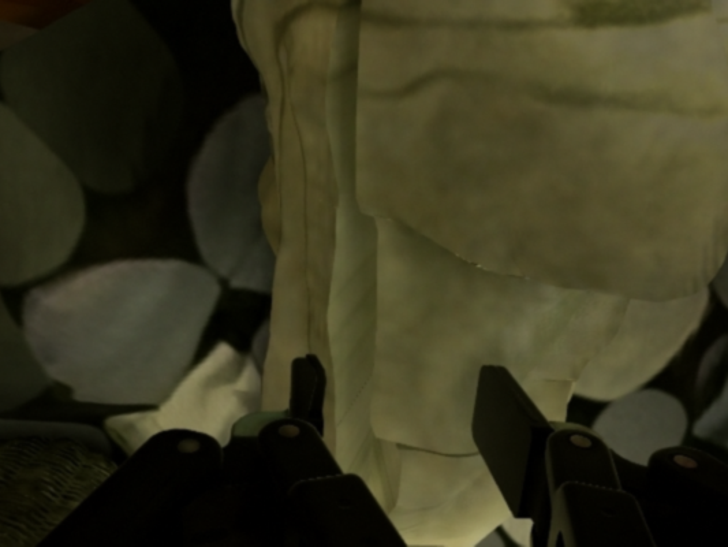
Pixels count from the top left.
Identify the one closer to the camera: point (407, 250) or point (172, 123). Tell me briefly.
It's point (407, 250).
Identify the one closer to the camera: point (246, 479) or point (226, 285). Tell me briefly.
It's point (246, 479).
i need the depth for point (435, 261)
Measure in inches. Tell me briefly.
Point (435, 261) sits about 6.9 inches away.
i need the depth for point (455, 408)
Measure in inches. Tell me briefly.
It's 7.7 inches away.
